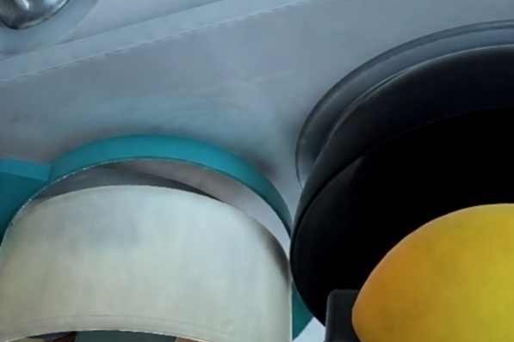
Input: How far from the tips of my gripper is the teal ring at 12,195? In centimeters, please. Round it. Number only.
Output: 21
